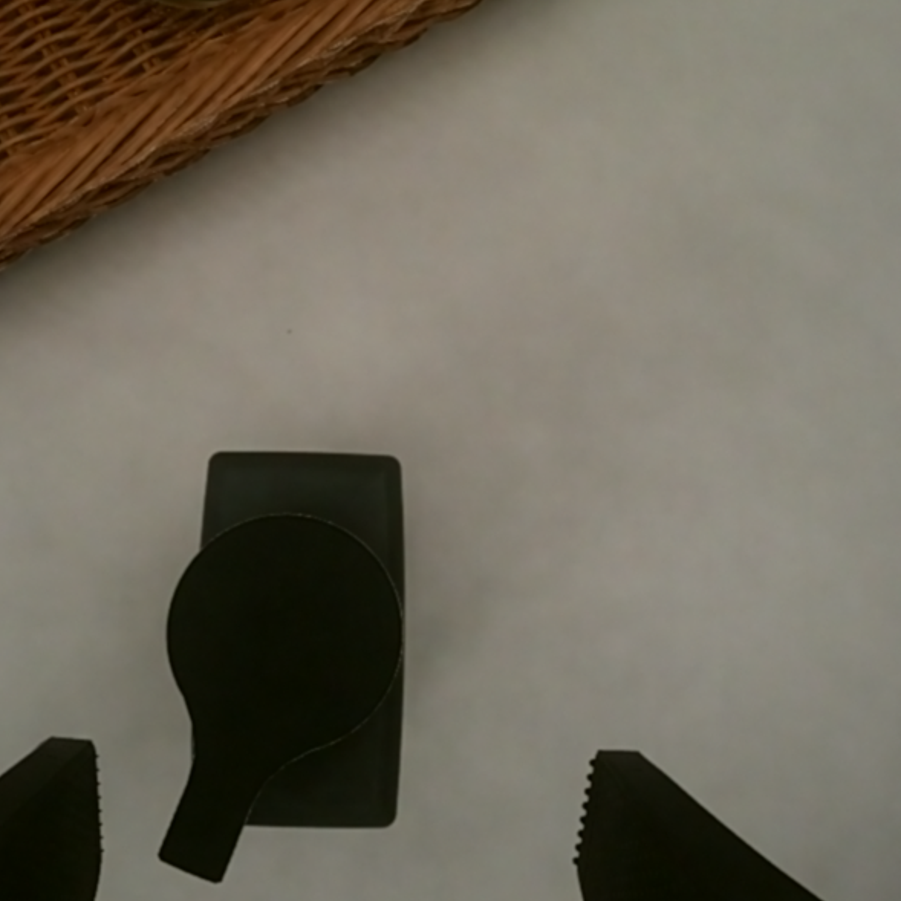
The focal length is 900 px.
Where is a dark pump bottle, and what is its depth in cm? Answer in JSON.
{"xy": [283, 594], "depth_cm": 11.5}
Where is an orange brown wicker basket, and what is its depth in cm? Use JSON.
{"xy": [306, 39], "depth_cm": 19.6}
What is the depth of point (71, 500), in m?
0.256
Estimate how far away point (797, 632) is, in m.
0.251
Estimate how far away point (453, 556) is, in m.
0.254
